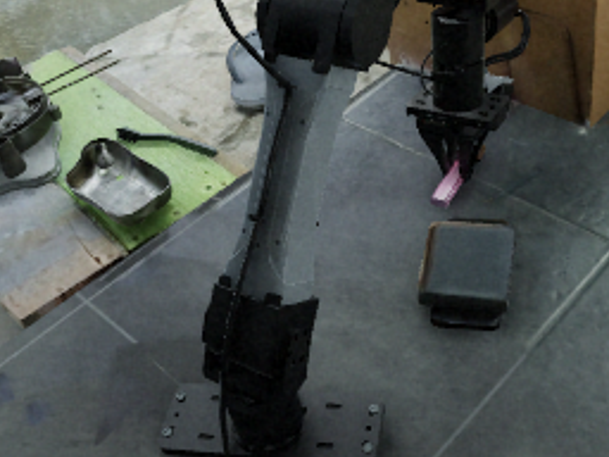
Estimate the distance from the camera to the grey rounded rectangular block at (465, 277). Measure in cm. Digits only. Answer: 84.8
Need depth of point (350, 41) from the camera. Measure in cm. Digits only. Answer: 62.7
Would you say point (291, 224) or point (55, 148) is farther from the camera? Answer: point (55, 148)
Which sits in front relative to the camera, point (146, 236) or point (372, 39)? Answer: point (372, 39)
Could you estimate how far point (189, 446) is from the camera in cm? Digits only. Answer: 77.6
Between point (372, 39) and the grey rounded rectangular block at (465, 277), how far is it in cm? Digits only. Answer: 29.7
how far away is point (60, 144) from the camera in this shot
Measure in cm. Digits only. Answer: 121.1
